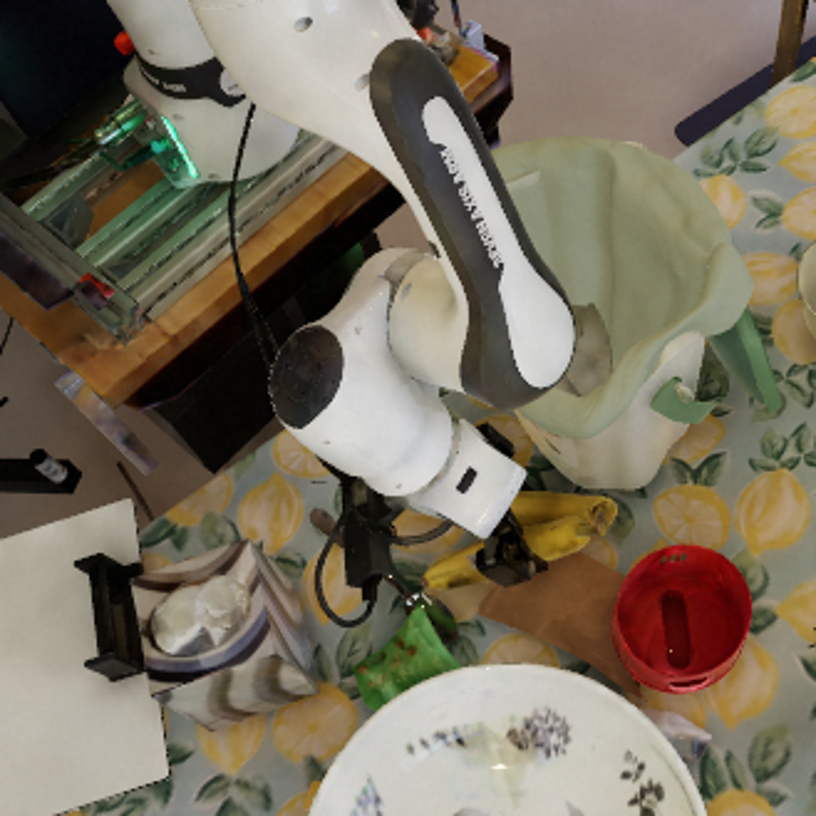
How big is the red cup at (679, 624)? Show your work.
True size ≈ 13.0 cm
Opposite edges: (660, 691), (701, 547)
Size in the image = √((701 - 660)² + (691 - 547)²) = 150 px
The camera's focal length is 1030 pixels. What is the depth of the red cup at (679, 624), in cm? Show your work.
Depth = focal length · true size / size in the image = 1030 · 13.0 / 150 = 89.3 cm
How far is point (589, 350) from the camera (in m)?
1.015
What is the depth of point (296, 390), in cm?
70.3
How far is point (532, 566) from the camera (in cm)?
93.4
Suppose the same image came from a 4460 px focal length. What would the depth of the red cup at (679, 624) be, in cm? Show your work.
Depth = focal length · true size / size in the image = 4460 · 13.0 / 150 = 386.5 cm
